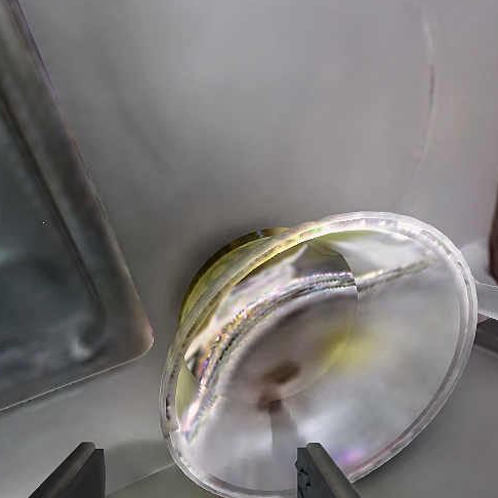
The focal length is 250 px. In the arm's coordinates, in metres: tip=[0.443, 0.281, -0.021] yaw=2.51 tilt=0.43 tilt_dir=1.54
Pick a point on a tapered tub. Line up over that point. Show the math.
Tapered tub: pixel (344, 337)
Going straight down, the gripper lands at: (183, 407)
Error right in the picture ≈ 0.082 m
Error up in the picture ≈ 0.004 m
Picture right, in the arm's axes = (cos(yaw), sin(yaw)) = (cos(2.51), sin(2.51)) = (-0.807, 0.590)
Picture up, in the arm's axes = (-sin(yaw), cos(yaw)) = (-0.590, -0.807)
Move = error right × picture right + error up × picture up = 0.082 × (-0.807, 0.590) + 0.004 × (-0.590, -0.807) = (-0.069, 0.045) m
New position = tip + move = (0.443, 0.281) + (-0.069, 0.045) = (0.374, 0.326) m
Distance to move = √((-0.069)² + 0.045²) = 0.082 m
Lined up before moving (within 0.02 m)? 0.082 ≥ 0.02, so no
